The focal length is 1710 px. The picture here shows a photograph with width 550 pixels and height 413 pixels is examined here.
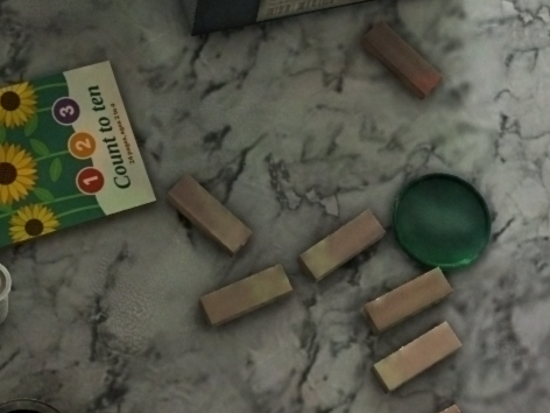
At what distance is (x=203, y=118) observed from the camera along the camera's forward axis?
57.94 inches

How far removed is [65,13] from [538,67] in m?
0.424

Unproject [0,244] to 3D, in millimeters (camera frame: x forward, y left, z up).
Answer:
(1401, 224, -31)

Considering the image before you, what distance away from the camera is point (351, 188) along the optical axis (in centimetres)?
147.3

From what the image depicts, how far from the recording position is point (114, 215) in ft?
4.691

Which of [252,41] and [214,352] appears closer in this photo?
[214,352]

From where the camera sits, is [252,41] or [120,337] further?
[252,41]

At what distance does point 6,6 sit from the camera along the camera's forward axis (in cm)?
147.6

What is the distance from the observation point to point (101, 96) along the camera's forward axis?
144.9 centimetres

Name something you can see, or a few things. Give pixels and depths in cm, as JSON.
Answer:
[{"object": "sunflower booklet", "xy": [32, 148], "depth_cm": 142.7}, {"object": "green lid", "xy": [427, 208], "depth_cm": 147.3}]

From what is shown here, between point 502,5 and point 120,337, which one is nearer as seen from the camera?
point 120,337

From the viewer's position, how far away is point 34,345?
1.387 meters

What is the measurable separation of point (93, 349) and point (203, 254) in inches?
4.81

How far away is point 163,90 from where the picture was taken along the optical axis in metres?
1.474

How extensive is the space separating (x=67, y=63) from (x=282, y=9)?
0.629ft

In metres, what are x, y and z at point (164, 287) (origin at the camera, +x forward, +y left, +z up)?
(1.419, 0.091, -0.067)

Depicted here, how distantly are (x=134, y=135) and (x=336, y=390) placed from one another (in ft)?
0.901

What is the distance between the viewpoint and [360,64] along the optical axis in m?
1.511
